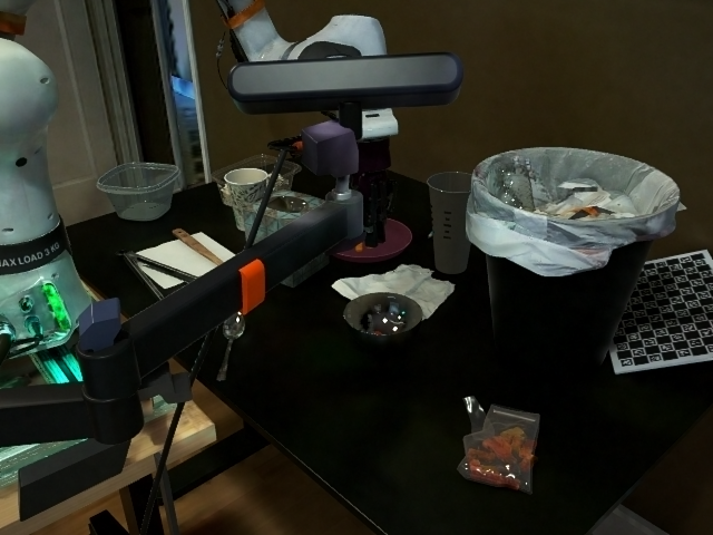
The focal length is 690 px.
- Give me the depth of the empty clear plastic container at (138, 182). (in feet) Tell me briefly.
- The camera is 5.3 feet from the empty clear plastic container at (138, 182).
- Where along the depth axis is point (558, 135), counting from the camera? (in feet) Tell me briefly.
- It's 4.5 feet away.
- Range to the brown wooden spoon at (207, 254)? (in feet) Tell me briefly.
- It's roughly 4.4 feet from the lens.
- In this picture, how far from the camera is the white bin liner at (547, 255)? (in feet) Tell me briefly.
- Depth: 2.8 feet.
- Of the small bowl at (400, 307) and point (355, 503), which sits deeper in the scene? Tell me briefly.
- Farther: the small bowl at (400, 307)
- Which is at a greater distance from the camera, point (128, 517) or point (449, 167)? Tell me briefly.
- Point (449, 167), I'd say.
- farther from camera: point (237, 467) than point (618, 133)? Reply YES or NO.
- YES
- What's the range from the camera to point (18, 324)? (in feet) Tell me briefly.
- I'd estimate 3.0 feet.
